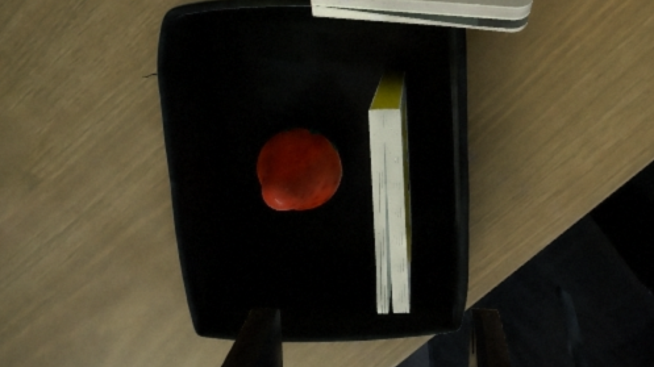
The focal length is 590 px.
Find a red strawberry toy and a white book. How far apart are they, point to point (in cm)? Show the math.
Red strawberry toy: at (300, 180), depth ≈ 29.1 cm
White book: at (395, 132), depth ≈ 22.6 cm
Difference in the image plane ≈ 5.6 cm
Depth difference = 29.1 - 22.6 = 6.5 cm
Straight-line distance = √(difference in the image plane² + depth difference²) = √(5.6² + 6.5²) = 8.6 cm
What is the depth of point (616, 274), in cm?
114.6
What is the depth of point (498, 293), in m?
1.154
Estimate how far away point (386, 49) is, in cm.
32.1
